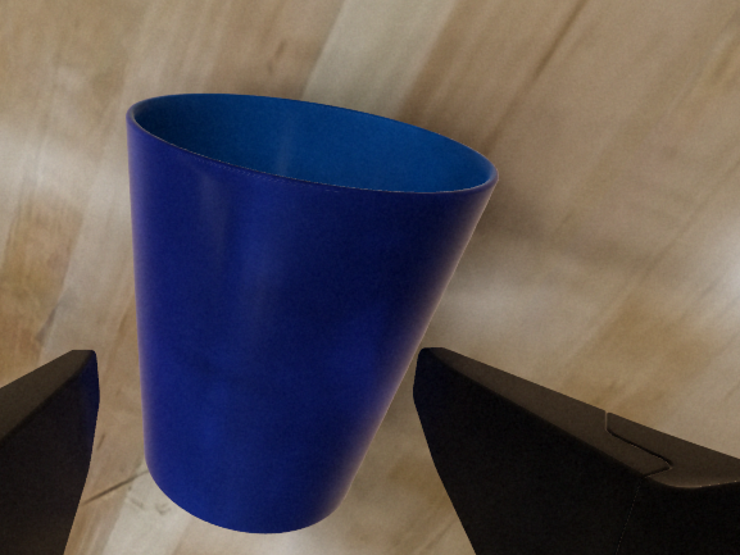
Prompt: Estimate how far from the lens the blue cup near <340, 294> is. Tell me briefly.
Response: From where the picture was taken, the blue cup near <340, 294> is about 11.9 centimetres away.

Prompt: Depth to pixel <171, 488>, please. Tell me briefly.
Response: Looking through the camera, pixel <171, 488> is about 15.1 centimetres away.

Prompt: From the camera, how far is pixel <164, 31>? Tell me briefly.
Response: The range from the camera to pixel <164, 31> is 18.1 centimetres.

